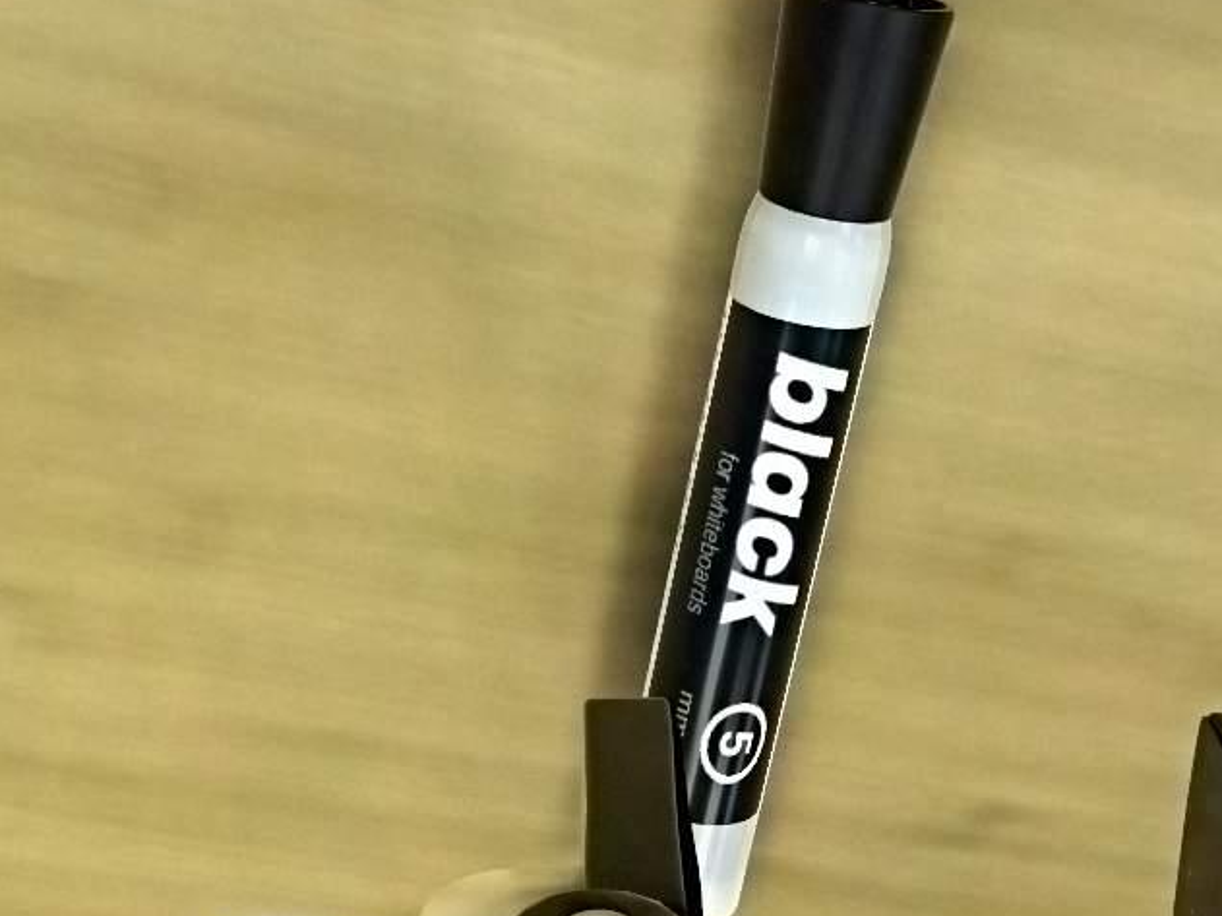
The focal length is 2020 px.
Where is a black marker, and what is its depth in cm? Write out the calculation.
Position in the image: (775, 339)
Edge pixels: (674, 546), (815, 576)
Size in pixels = √((815 − 674)² + (576 − 546)²) = 144 px
True size ≈ 1.7 cm
Distance from the camera = focal length × true size ÷ size in pixels = 2020 × 1.7 ÷ 144 = 23.8 cm
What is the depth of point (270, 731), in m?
0.262
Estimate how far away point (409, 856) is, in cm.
27.4
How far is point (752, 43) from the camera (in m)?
0.229
